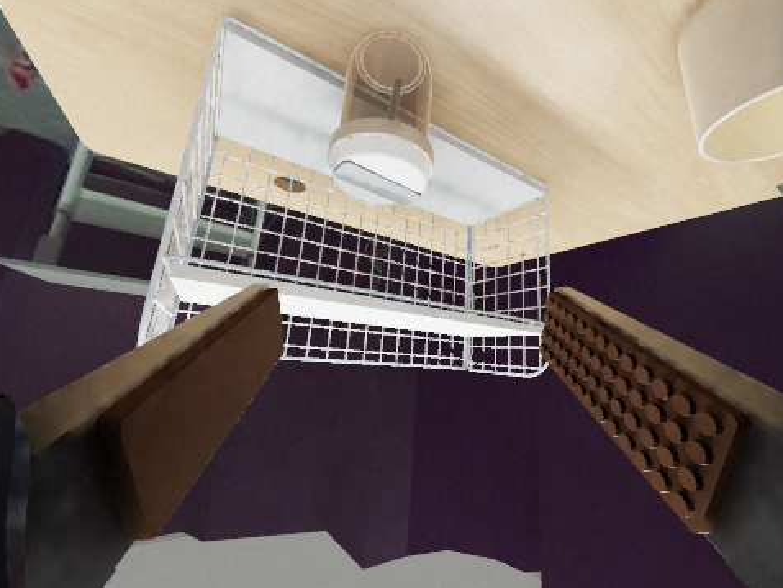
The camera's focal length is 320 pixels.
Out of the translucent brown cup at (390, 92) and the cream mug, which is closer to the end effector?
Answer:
The translucent brown cup sits closer.
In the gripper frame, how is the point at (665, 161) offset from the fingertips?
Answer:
The gripper should go 30.7 cm to the right, 6.7 cm up and 29.0 cm forward.
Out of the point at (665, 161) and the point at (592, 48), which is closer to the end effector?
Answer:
The point at (592, 48) sits closer.
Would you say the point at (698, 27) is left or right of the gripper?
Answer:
My answer: right.
